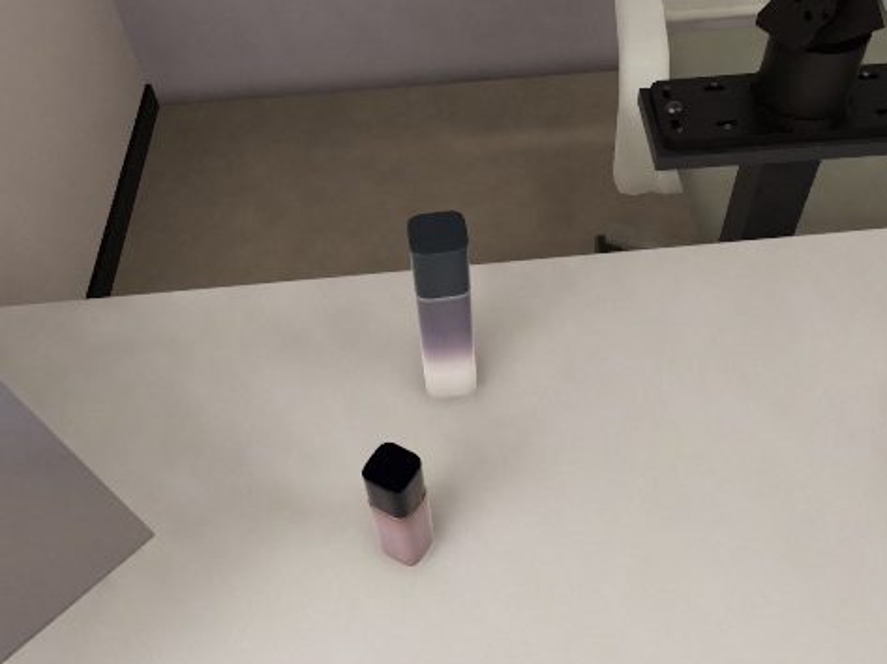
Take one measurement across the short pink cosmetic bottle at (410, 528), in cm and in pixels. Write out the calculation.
Actual size: about 2.8 cm
Opposite edges: (377, 535), (430, 524)
Apparent size = sqrt((430 - 377)^2 + (535 - 524)^2) = 54 px
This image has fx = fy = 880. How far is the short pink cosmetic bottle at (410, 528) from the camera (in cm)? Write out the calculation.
Depth = focal length * actual size / apparent size = 880 * 2.8 / 54 = 45.6 cm
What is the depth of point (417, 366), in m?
0.534
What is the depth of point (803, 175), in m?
0.654
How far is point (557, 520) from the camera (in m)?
0.466
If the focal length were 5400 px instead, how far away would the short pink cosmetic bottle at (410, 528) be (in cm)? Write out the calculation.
Depth = focal length * actual size / apparent size = 5400 * 2.8 / 54 = 280.0 cm
